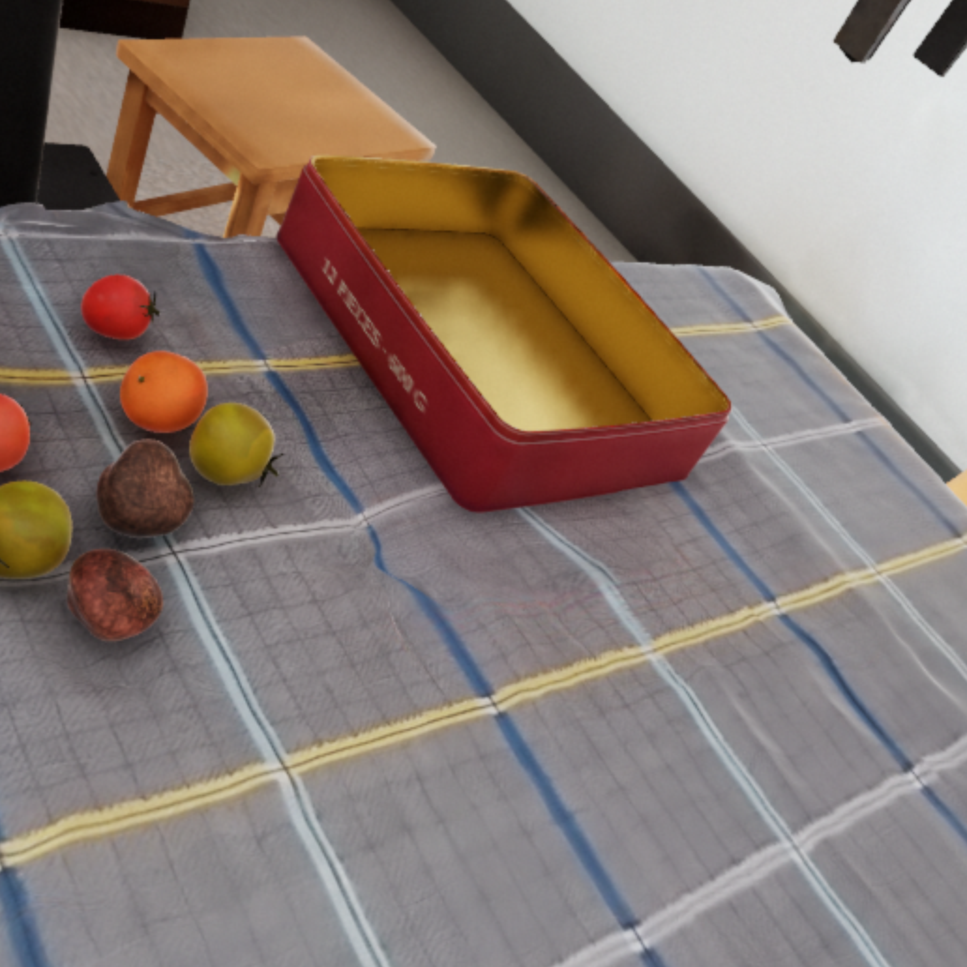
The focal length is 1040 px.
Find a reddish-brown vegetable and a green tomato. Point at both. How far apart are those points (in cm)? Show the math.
Reddish-brown vegetable: at (130, 593), depth ≈ 38.1 cm
Green tomato: at (238, 430), depth ≈ 45.1 cm
Difference across the image ≈ 7.7 cm
Depth difference = 45.1 - 38.1 = 7.0 cm
Straight-line distance = √(difference across the image² + depth difference²) = √(7.7² + 7.0²) = 10.4 cm
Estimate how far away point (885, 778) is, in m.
0.507
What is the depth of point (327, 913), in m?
0.360
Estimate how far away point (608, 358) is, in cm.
66.2
